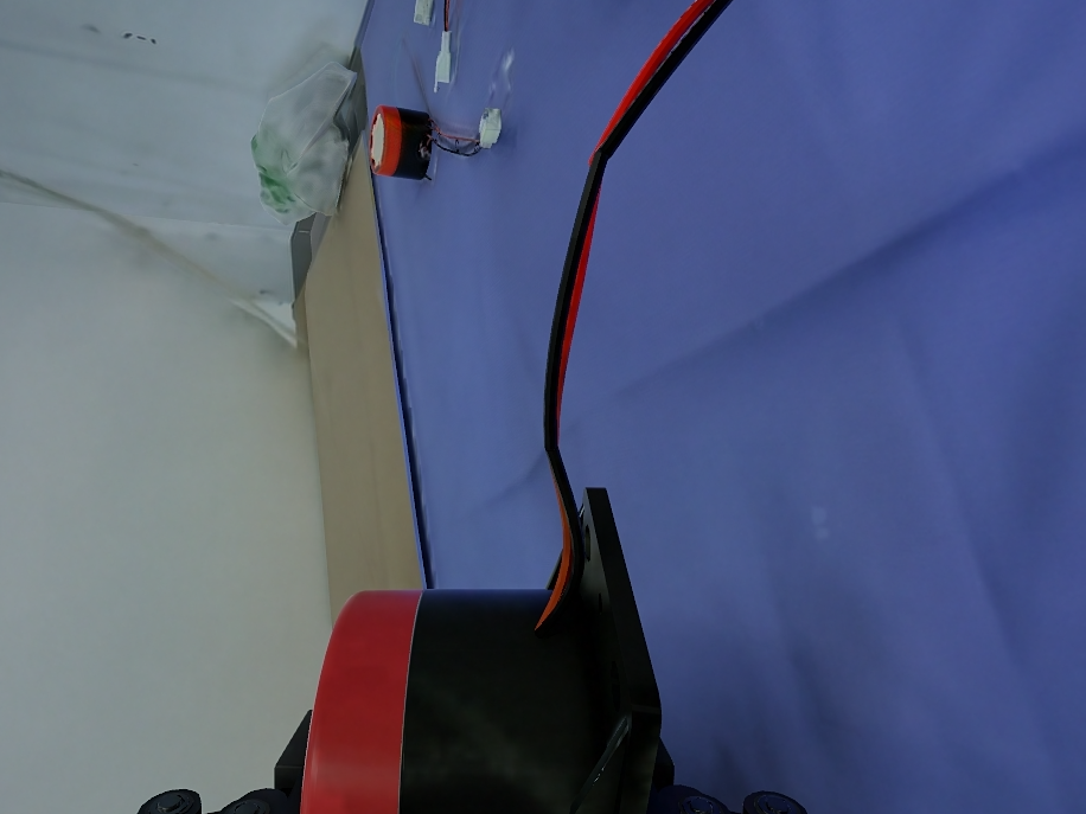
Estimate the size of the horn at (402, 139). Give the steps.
Physical size: about 5.2 cm
Edge pixels: (397, 177), (407, 109)
Size in the image = sqrt((407 - 397)^2 + (177 - 109)^2) = 69 px
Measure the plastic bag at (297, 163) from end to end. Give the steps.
Physical size: about 16.6 cm
Edge pixels: (292, 223), (306, 79)
Size in the image = sqrt((306 - 292)^2 + (223 - 79)^2) = 145 px
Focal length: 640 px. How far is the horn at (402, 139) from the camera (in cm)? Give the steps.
Distance = focal length * physical size / size in the image = 640 * 5.2 / 69 = 48.2 cm
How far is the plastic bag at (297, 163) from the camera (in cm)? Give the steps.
Distance = focal length * physical size / size in the image = 640 * 16.6 / 145 = 73.3 cm
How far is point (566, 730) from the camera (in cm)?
8.1
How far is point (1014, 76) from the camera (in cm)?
15.5
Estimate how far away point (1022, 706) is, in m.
0.15
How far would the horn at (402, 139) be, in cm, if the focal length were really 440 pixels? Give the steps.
Distance = focal length * physical size / size in the image = 440 * 5.2 / 69 = 33.2 cm
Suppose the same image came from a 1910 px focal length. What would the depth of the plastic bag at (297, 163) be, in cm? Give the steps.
Distance = focal length * physical size / size in the image = 1910 * 16.6 / 145 = 218.7 cm
